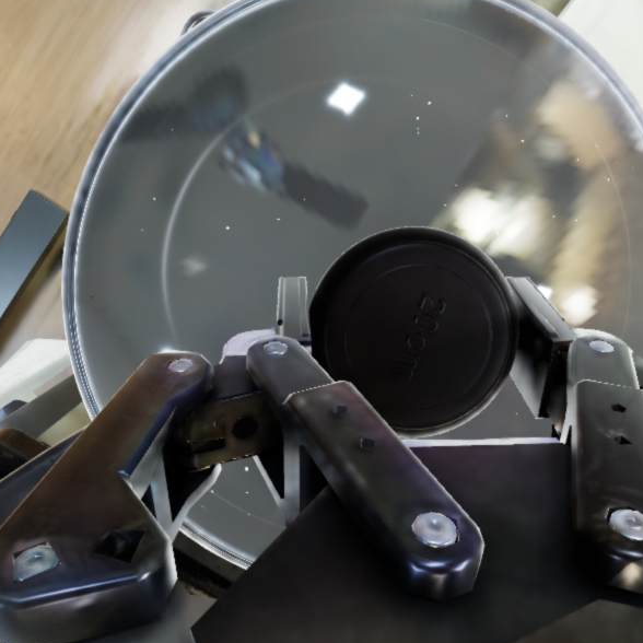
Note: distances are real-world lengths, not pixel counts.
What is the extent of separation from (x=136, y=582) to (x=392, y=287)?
0.297 ft

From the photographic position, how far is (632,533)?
75 millimetres

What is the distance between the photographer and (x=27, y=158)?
1.111m

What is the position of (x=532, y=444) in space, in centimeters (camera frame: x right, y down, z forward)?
(3.5, 2.1, 10.2)

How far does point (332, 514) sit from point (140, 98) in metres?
0.146

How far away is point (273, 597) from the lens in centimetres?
7.6

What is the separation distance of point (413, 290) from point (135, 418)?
0.073 m

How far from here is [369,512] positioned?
7.9 cm

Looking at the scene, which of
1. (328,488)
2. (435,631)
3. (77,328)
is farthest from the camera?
(77,328)

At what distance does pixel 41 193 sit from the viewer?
3.541ft

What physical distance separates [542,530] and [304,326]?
0.070 metres

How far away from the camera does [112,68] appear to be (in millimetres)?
1092

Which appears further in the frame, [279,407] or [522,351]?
[522,351]

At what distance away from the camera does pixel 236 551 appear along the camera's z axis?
8.29 inches

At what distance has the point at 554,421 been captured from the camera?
0.137m

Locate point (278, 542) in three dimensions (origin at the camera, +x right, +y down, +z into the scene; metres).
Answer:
(-0.006, 0.031, 0.085)

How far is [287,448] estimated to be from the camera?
107mm

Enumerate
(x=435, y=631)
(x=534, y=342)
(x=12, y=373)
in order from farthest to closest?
(x=12, y=373) → (x=534, y=342) → (x=435, y=631)

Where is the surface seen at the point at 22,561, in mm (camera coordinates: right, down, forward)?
(-36, 29, 76)

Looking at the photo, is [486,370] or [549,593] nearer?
[549,593]
